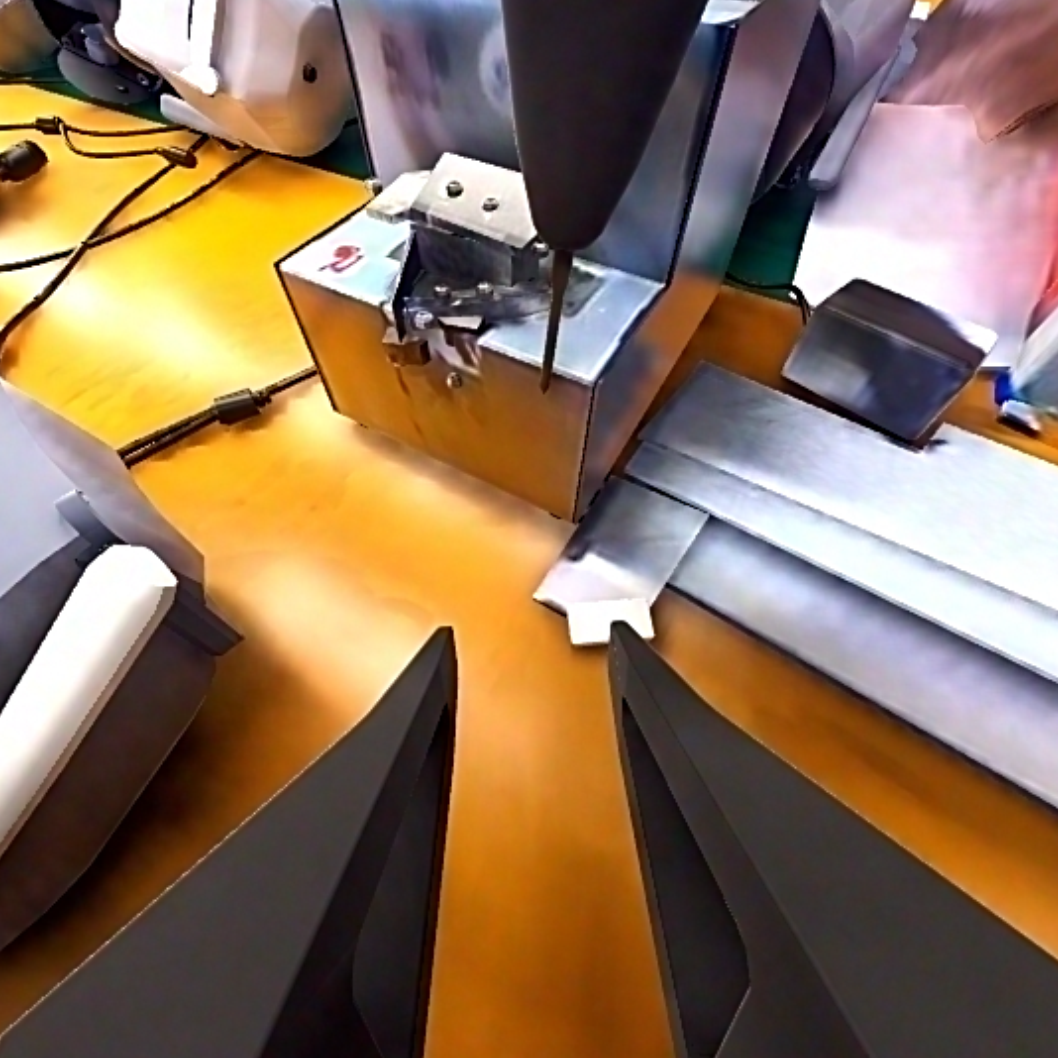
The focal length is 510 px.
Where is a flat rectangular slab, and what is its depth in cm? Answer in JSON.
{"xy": [607, 559], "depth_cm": 18.9}
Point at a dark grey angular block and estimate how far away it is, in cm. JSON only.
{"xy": [880, 333], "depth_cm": 21.2}
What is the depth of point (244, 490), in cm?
21.9
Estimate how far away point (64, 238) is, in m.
0.341
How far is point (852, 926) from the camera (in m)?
0.040
